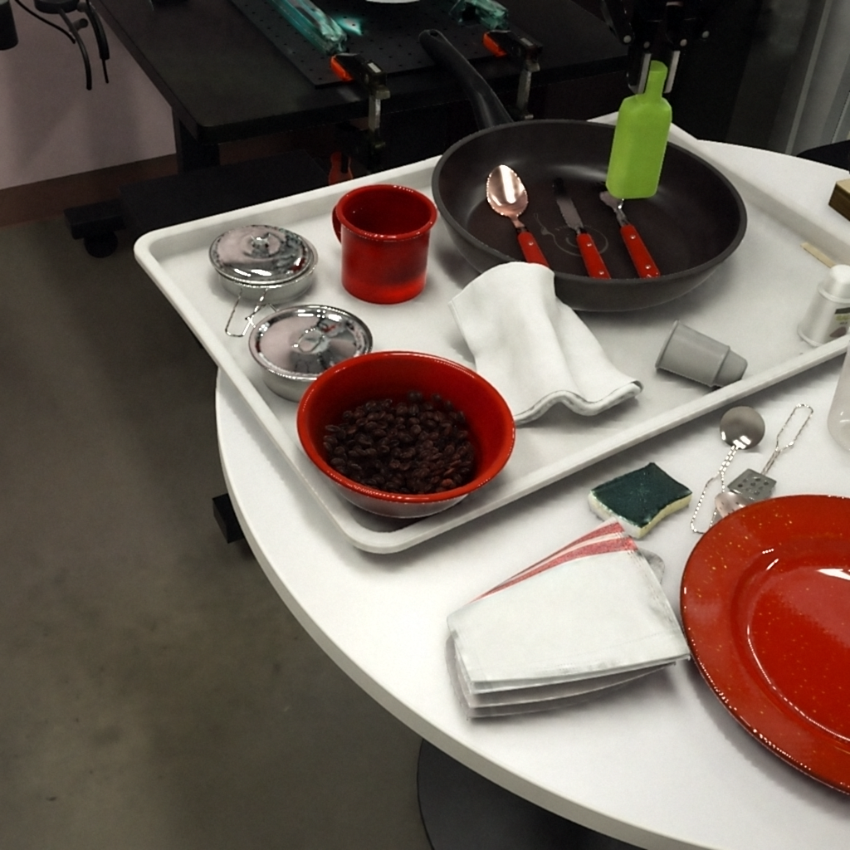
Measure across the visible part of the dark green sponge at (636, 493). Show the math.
Physical size ≈ 4.6 cm
Opposite edges: (623, 474), (656, 521)
Apparent size = √((656 - 623)² + (521 - 474)²) = 57 px
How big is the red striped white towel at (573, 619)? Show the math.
Physical size ≈ 15.2 cm
Opposite edges: (448, 671), (660, 584)
Apparent size = √((660 - 448)² + (671 - 584)²) = 229 px
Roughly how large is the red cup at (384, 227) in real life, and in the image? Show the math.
Physical size ≈ 11.5 cm
Opposite edges: (384, 184), (384, 304)
Apparent size = 304 - 184 = 120 px
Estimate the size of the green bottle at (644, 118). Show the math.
Physical size ≈ 11.8 cm
Opposite edges: (628, 198), (656, 60)
Apparent size = √((656 - 628)² + (198 - 60)²) = 141 px
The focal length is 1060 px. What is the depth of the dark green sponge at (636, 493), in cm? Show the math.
Depth = focal length · physical size / apparent size = 1060 · 4.6 / 57 = 85.5 cm
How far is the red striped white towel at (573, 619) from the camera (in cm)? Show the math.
Depth = focal length · physical size / apparent size = 1060 · 15.2 / 229 = 70.4 cm
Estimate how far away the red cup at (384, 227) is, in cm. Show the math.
Depth = focal length · physical size / apparent size = 1060 · 11.5 / 120 = 101.6 cm
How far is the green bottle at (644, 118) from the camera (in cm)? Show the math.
Depth = focal length · physical size / apparent size = 1060 · 11.8 / 141 = 88.7 cm
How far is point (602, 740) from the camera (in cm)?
67.1
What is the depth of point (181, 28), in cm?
130.3
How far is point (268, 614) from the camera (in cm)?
162.3
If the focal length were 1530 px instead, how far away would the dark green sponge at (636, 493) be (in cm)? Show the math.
Depth = focal length · physical size / apparent size = 1530 · 4.6 / 57 = 123.5 cm
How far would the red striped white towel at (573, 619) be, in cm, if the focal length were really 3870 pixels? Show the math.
Depth = focal length · physical size / apparent size = 3870 · 15.2 / 229 = 256.9 cm
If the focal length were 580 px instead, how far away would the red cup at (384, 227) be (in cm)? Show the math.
Depth = focal length · physical size / apparent size = 580 · 11.5 / 120 = 55.6 cm
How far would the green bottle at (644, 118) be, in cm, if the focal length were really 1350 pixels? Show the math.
Depth = focal length · physical size / apparent size = 1350 · 11.8 / 141 = 113.0 cm
